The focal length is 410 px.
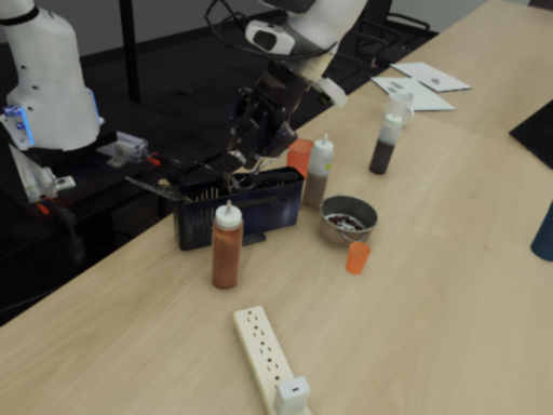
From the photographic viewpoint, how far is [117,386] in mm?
558

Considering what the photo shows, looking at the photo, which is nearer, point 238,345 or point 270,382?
point 270,382

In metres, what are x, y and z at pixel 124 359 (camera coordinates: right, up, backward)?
(-0.218, -0.218, -0.590)

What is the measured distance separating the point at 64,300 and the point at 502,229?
91.8 centimetres

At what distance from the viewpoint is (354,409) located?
573 mm

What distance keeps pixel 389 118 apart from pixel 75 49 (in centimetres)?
69.4

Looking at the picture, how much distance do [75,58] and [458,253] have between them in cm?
85.5

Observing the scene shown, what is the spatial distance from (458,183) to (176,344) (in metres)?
0.839

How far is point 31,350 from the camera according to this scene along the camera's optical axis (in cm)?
58.3

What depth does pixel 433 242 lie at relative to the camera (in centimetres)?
88.4

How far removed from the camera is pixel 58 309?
64.1cm

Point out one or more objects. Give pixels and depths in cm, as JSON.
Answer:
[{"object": "sauce bottle", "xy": [320, 160], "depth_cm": 85.1}, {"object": "white power strip", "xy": [258, 330], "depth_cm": 62.6}, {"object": "small orange cup", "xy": [358, 248], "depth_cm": 78.5}]

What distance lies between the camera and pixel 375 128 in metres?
1.303

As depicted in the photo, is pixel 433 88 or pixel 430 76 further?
pixel 430 76

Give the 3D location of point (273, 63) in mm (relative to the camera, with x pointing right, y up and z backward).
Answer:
(-4, 213, -607)

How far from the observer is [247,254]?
0.788m

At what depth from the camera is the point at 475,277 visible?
815 mm
